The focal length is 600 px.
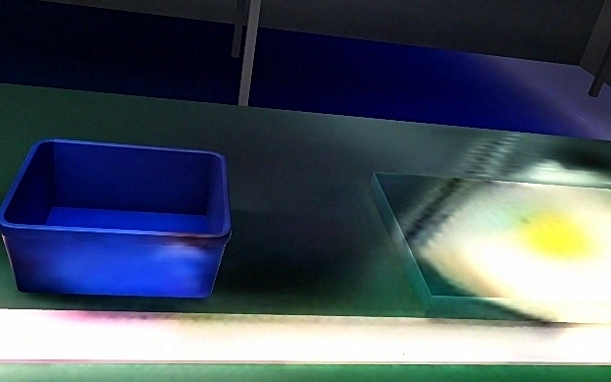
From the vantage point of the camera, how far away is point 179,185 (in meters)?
0.504

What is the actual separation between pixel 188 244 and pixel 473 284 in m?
0.219

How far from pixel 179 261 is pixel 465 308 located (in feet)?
0.704

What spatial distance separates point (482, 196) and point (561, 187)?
0.110m

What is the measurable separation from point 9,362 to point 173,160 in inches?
7.79

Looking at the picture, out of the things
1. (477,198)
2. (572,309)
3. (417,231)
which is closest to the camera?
(572,309)

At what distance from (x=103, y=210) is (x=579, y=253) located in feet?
1.345

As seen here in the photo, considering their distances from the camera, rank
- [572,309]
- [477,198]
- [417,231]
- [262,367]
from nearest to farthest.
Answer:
[262,367], [572,309], [417,231], [477,198]

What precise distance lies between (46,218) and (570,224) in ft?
1.528

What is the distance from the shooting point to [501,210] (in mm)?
572

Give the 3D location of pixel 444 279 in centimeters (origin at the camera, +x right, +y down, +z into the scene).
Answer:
(10.6, 6.8, 46.2)

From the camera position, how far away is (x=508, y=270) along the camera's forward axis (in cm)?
48.7

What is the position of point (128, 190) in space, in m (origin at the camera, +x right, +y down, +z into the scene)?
(-0.147, -0.001, 0.498)

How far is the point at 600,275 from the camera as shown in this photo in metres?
0.504

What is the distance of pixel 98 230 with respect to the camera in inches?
15.07

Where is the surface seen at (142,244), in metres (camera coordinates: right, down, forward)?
(-0.106, 0.035, 0.391)

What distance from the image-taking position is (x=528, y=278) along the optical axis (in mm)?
482

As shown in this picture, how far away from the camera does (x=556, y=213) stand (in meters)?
0.586

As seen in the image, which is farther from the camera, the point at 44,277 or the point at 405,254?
the point at 405,254

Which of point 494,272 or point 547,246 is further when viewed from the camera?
point 547,246

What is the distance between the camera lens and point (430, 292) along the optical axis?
447mm

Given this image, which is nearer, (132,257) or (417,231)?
(132,257)

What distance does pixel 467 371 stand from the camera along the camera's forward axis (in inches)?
16.47
